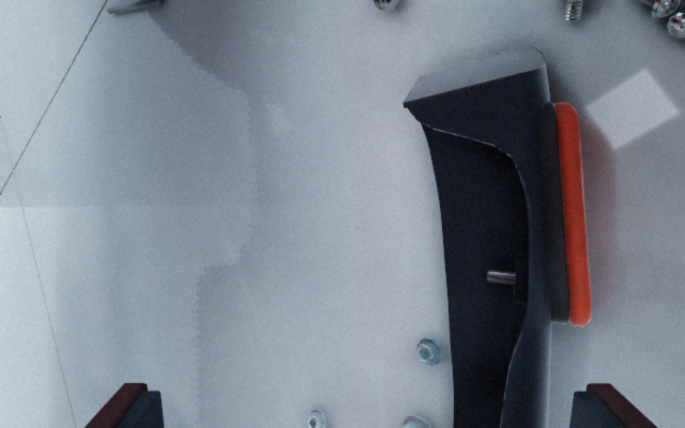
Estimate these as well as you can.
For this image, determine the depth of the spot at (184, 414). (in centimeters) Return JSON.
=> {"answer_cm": 35.8}
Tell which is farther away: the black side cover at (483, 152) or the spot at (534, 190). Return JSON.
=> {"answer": "black side cover at (483, 152)"}
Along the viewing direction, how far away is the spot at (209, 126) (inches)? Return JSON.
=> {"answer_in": 13.0}
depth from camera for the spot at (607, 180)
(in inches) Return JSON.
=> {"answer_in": 7.1}
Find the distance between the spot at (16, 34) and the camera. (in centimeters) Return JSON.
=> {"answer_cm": 54.9}
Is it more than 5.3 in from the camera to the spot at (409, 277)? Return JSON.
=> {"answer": true}
